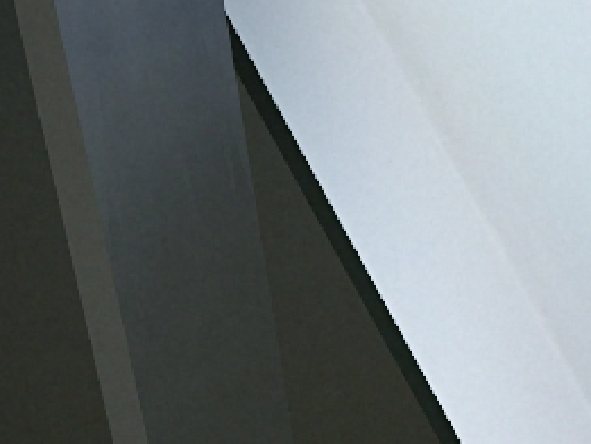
Please report the distance between the lens and pixel (121, 220). [m]
1.30 m

Depth estimate for pixel (225, 320), please. [m]
1.36 m

0.8 m: is pixel (198, 125) farther than that from the camera? Yes or no?
Yes

Say whether pixel (202, 218) is located less than 0.7 m from the camera that shot this. Yes or no?
No

Pixel (177, 225) is how far from the camera? [m]
1.31 m

How far from the camera would you say pixel (216, 202) is? [m]
1.31 m

